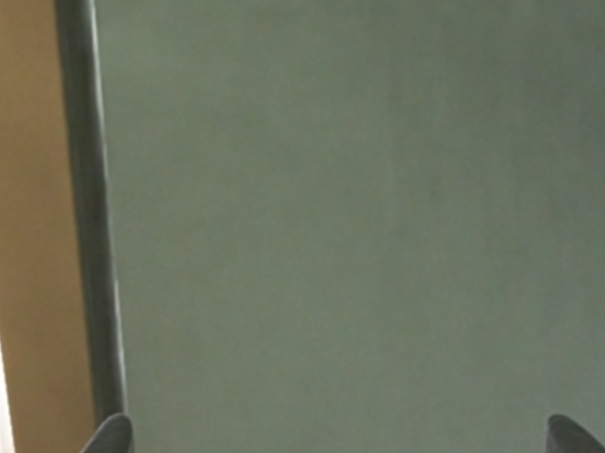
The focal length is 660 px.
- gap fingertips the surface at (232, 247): 8.8 centimetres
